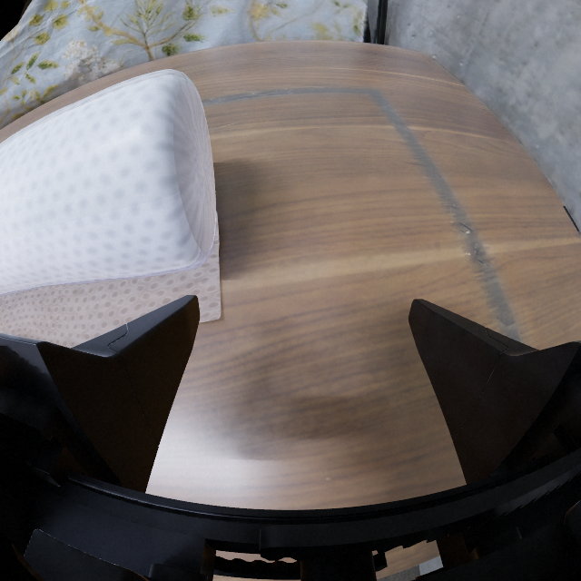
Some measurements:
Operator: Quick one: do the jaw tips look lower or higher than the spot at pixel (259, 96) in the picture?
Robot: Lower.
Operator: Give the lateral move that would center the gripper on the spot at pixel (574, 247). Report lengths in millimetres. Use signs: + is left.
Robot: -333
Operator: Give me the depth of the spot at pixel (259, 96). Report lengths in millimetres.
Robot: 299
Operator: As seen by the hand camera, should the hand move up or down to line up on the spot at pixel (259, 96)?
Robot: up
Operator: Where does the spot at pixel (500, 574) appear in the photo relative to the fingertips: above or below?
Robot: Below.
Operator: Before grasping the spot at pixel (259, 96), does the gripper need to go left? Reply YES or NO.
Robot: YES.
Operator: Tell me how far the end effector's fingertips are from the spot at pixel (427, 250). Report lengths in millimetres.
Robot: 146
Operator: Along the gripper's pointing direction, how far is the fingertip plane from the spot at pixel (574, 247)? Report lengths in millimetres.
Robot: 121
